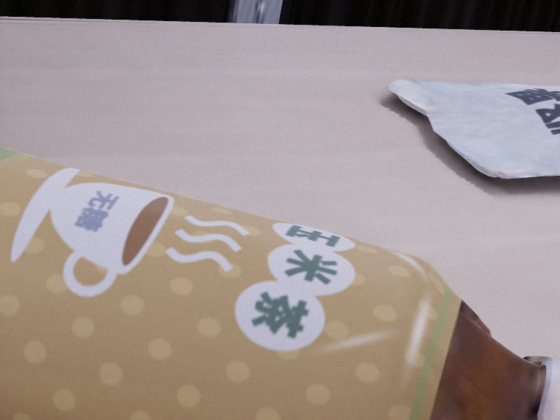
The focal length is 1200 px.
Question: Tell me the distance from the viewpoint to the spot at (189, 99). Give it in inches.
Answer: Depth: 21.3 in.

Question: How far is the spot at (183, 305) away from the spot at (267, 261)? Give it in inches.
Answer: Estimated: 0.9 in.

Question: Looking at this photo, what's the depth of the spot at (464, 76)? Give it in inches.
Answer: That's 25.6 in.

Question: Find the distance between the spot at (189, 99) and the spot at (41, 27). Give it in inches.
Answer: Looks like 4.2 in.

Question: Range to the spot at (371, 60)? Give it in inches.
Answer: Maybe 25.4 in.

